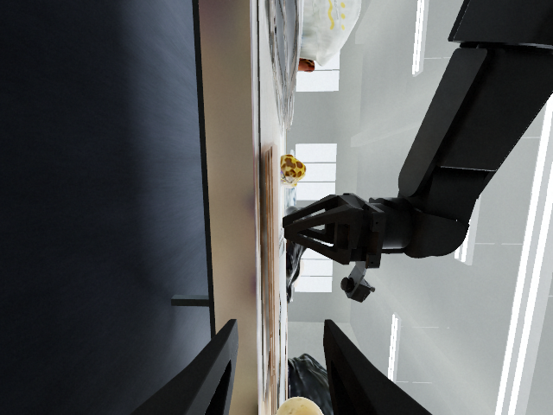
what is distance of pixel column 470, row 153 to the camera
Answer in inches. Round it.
9 in
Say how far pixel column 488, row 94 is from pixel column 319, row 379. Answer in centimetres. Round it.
123 cm
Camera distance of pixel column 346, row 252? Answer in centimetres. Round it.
25 cm
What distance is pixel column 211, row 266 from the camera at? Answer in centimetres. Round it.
23 cm
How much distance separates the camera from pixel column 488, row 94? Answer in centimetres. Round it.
19 cm
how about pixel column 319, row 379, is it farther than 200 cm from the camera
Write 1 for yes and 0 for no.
0
